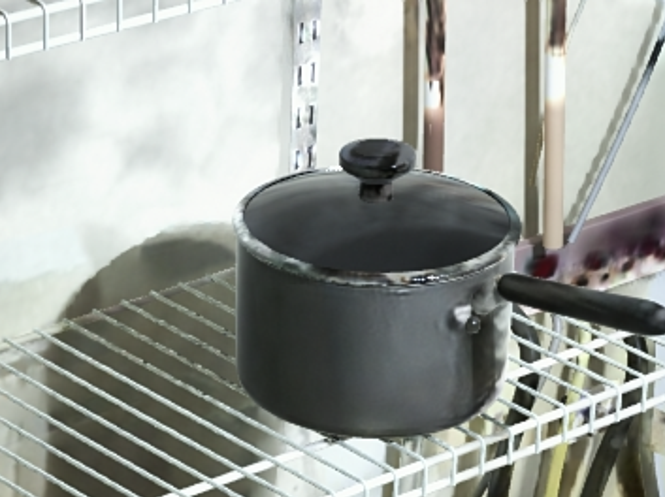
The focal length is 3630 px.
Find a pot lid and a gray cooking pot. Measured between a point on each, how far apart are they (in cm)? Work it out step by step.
Pot lid: pixel (373, 228), depth ≈ 233.9 cm
Gray cooking pot: pixel (326, 364), depth ≈ 233.5 cm
Gap in the image plane ≈ 9.2 cm
Depth gap = 233.9 - 233.5 = 0.4 cm
Straight-line distance = √(gap in the image plane² + depth gap²) = √(9.2² + 0.4²) = 9.2 cm
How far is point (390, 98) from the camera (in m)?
2.668
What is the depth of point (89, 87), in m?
2.464
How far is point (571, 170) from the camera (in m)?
2.836
